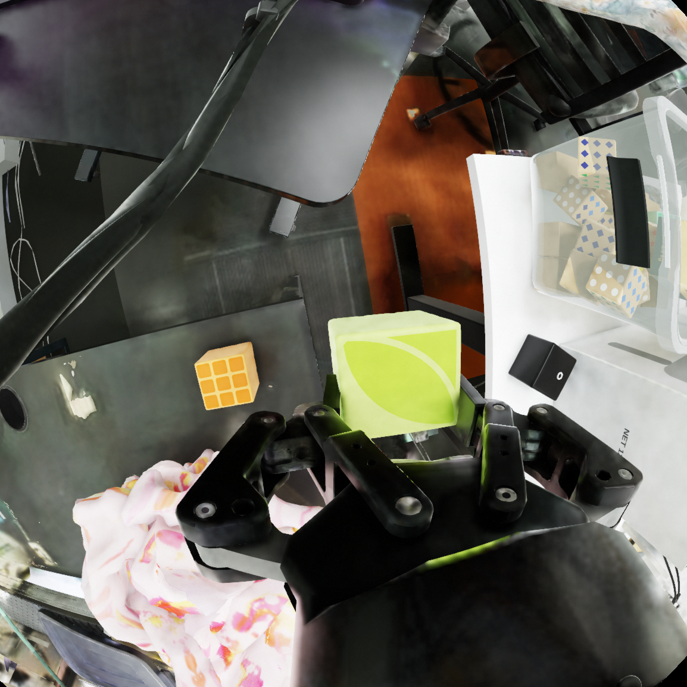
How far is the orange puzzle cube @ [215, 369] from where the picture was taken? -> ~12.5 inches
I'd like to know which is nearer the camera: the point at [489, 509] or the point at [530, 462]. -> the point at [489, 509]
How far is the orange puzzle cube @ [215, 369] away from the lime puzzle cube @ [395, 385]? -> ~9.2 inches
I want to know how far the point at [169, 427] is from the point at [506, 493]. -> ~16.6 inches
